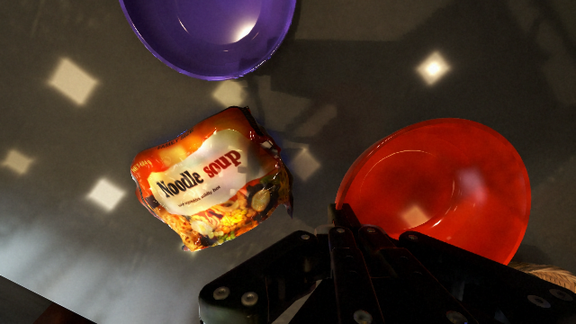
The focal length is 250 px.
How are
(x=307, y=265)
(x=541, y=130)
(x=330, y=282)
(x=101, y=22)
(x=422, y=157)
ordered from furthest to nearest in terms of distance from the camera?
(x=541, y=130) > (x=101, y=22) > (x=422, y=157) > (x=307, y=265) > (x=330, y=282)

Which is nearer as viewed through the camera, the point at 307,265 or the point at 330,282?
the point at 330,282

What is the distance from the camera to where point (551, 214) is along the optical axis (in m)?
0.334

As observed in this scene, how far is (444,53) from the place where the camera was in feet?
0.830

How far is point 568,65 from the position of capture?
0.260 meters

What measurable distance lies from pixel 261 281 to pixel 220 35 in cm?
23.0

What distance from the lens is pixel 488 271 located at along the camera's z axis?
93 mm

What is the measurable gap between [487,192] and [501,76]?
0.153 m

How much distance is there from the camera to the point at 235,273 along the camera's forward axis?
0.091 meters

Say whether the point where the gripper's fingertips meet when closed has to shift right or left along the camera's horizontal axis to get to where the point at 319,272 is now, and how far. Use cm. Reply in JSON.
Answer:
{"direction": "left", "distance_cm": 1.9}

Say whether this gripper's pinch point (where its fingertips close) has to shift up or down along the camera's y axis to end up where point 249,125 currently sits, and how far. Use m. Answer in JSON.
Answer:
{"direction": "up", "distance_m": 0.075}

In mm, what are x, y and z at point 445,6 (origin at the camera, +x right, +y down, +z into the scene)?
(150, -148, 237)

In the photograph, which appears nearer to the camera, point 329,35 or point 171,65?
point 171,65

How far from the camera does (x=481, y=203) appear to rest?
7.72 inches

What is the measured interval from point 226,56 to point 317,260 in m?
0.210

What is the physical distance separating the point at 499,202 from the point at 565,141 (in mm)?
209

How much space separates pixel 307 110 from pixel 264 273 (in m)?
0.207

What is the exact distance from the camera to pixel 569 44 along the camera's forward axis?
0.828ft

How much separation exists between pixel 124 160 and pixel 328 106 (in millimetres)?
242

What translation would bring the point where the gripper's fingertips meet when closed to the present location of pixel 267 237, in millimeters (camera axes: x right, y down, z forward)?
(-61, 65, 168)

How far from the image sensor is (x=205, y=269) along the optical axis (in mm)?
358

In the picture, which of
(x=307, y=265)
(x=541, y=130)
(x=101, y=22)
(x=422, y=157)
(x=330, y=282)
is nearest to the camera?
(x=330, y=282)

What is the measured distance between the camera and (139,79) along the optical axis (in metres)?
0.256

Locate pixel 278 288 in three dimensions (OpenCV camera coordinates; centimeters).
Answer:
(-0.4, 5.1, 10.1)

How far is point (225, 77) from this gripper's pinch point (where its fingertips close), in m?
0.147

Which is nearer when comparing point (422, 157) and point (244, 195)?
point (422, 157)

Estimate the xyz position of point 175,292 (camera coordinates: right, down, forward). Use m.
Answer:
(-0.170, 0.196, 0.374)
